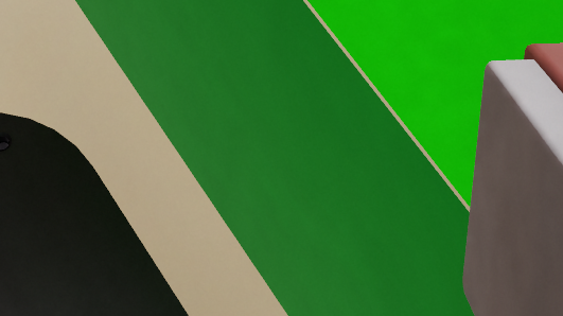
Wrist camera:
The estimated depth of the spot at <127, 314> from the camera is 61 cm.
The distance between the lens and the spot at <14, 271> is 62 cm.
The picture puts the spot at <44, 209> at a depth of 63 cm.
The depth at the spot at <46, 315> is 61 cm.
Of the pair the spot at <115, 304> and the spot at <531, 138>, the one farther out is the spot at <115, 304>.
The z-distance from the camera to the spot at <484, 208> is 8 cm.
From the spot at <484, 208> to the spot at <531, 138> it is 1 cm.
